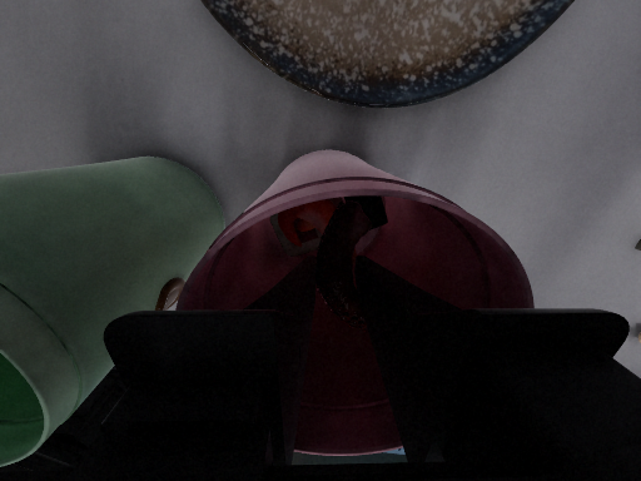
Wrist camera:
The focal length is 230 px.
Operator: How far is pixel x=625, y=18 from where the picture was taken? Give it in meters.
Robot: about 0.160 m
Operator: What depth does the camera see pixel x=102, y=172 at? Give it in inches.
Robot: about 5.1 in
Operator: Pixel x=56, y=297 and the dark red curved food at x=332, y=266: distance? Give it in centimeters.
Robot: about 9.9 cm
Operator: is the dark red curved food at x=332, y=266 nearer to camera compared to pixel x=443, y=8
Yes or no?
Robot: yes
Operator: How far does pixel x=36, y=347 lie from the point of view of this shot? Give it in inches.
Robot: about 2.8 in
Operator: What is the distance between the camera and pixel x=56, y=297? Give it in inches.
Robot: about 3.1 in
